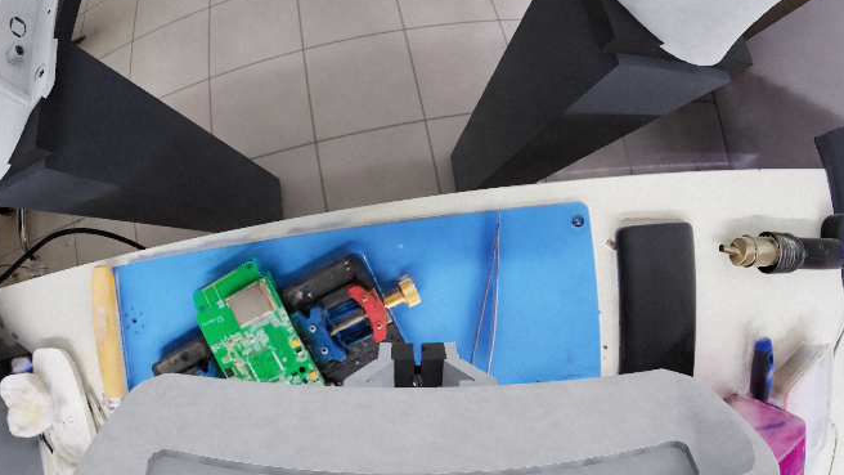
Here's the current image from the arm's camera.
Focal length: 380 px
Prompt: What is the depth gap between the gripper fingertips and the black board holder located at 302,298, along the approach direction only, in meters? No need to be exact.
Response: 0.05 m

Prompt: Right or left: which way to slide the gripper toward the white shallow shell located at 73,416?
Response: left

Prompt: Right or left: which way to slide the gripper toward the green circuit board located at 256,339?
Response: left

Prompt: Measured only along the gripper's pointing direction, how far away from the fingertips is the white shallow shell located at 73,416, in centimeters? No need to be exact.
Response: 2 cm

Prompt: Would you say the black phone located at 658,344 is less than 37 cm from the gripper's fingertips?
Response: yes

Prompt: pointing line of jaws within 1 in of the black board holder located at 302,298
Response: no

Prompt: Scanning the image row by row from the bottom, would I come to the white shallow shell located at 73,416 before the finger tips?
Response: yes

